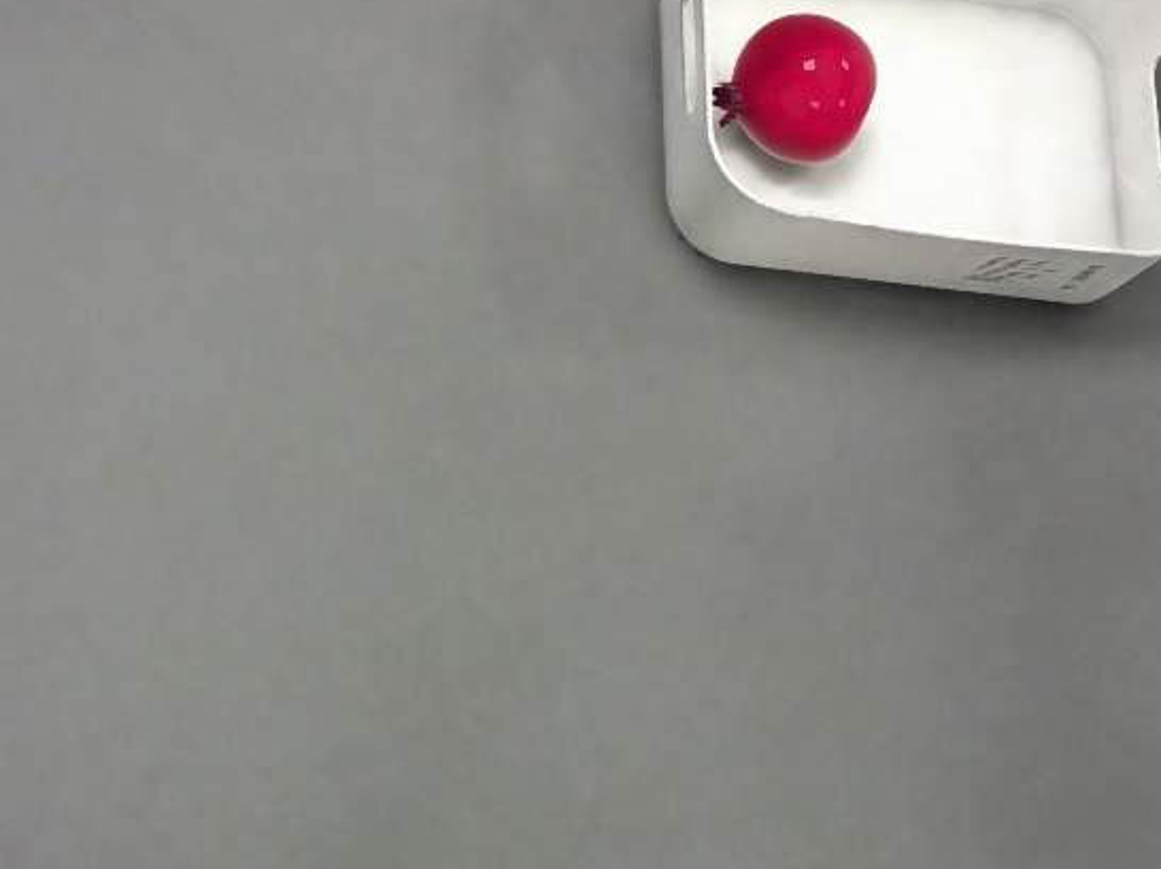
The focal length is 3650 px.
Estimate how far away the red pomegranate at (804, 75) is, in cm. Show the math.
Physical span ≈ 7.7 cm
Endpoints: (764, 150), (835, 19)
Span in the image = √((835 − 764)² + (150 − 19)²) = 149 px
Depth = focal length × physical span / span in the image = 3650 × 7.7 / 149 = 188.6 cm
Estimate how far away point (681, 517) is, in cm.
182.7
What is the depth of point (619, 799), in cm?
175.5
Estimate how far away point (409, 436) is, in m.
1.80
